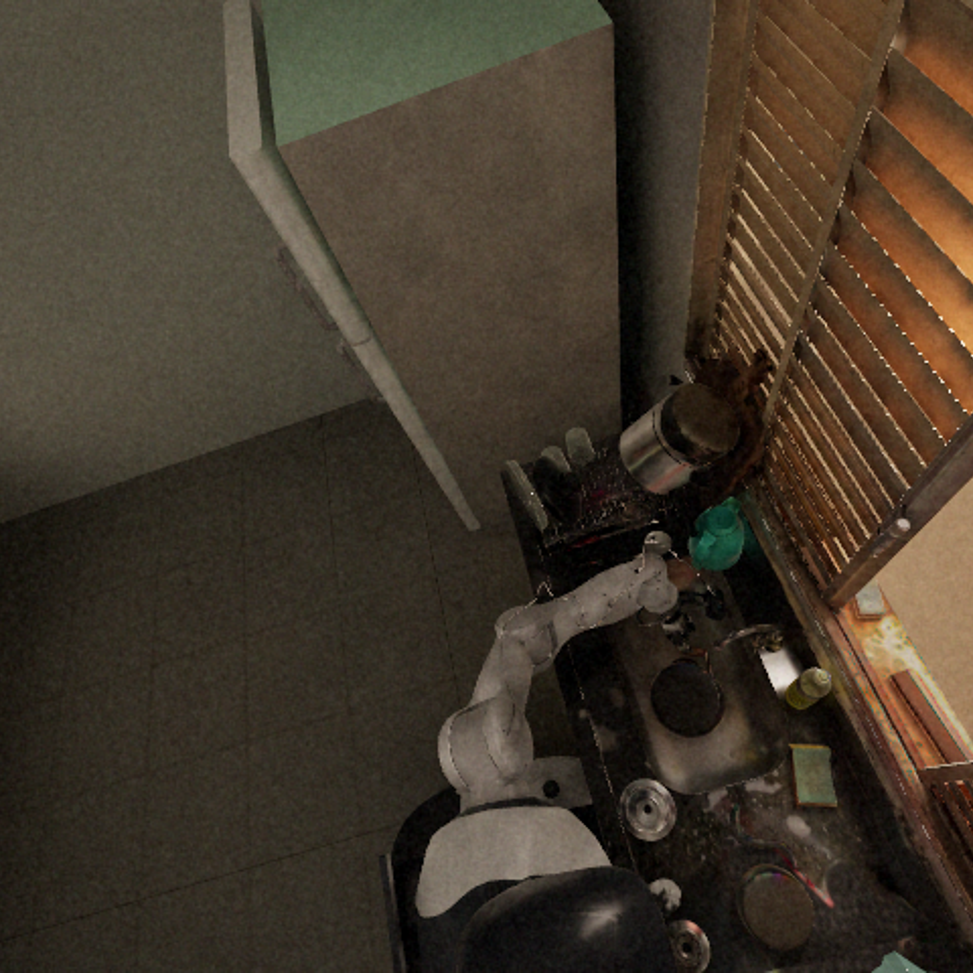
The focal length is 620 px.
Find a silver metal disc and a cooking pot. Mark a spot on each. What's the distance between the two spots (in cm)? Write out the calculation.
Silver metal disc: at (641, 793), depth ≈ 128.8 cm
Cooking pot: at (692, 414), depth ≈ 125.2 cm
Offset across the image ≈ 79.3 cm
Depth offset = 128.8 - 125.2 = 3.6 cm
Distance = √(offset across the image² + depth offset²) = √(79.3² + 3.6²) = 79.4 cm
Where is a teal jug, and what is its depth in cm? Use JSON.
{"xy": [704, 546], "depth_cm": 134.3}
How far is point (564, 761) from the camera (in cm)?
178.7
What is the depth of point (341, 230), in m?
1.22
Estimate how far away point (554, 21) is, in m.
1.06
